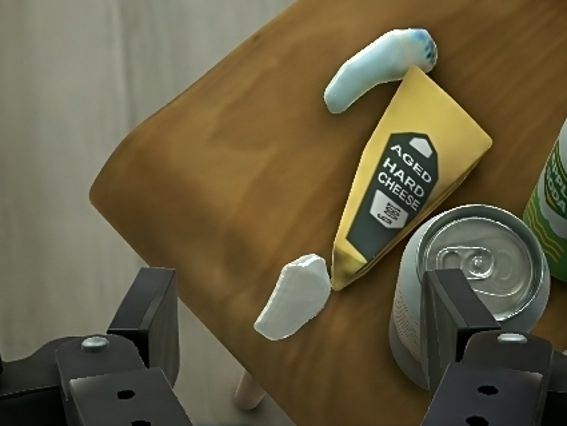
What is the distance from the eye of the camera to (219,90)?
0.543 m

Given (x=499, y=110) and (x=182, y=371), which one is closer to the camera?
(x=499, y=110)

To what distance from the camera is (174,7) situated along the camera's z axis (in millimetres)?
1264

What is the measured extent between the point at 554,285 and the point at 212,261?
19.5 centimetres

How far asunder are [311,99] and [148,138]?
0.102 m

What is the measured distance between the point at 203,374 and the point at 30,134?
1.361 ft

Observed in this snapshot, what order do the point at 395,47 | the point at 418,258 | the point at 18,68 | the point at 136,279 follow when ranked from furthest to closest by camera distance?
1. the point at 18,68
2. the point at 395,47
3. the point at 418,258
4. the point at 136,279

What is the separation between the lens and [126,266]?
113.2cm

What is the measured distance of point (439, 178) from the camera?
49.6cm

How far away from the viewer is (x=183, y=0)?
4.157ft

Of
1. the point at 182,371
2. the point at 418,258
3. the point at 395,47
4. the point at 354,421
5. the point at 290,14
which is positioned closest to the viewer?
the point at 418,258

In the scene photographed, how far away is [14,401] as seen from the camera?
0.127 meters

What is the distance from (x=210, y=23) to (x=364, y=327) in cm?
84.4

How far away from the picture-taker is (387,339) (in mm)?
486

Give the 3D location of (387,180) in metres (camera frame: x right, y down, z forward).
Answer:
(0.059, -0.018, 0.496)

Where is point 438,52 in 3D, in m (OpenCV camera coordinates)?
(0.097, -0.101, 0.555)

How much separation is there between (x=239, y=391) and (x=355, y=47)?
1.804ft

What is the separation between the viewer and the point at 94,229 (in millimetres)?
1153

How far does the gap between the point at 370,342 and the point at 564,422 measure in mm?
360

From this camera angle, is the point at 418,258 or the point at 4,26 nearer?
the point at 418,258

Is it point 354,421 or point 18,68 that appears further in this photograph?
point 18,68

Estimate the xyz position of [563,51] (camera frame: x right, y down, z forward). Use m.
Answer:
(0.176, -0.102, 0.554)

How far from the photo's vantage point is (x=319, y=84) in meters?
0.544
